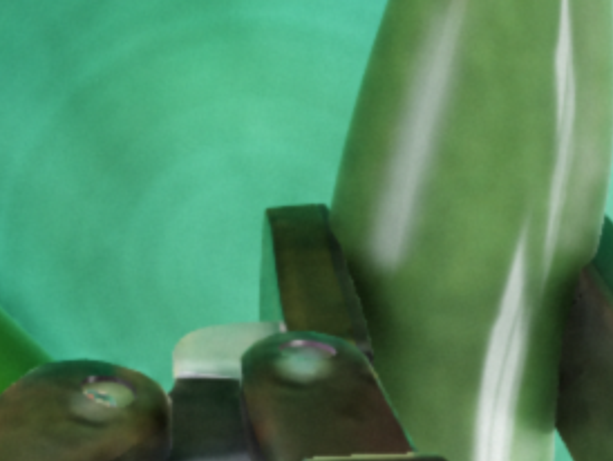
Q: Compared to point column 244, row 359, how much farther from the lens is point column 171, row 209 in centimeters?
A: 6.9
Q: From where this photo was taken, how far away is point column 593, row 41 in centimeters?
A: 14.6
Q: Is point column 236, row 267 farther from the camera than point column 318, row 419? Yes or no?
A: Yes.
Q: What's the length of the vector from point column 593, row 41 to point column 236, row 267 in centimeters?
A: 7.0
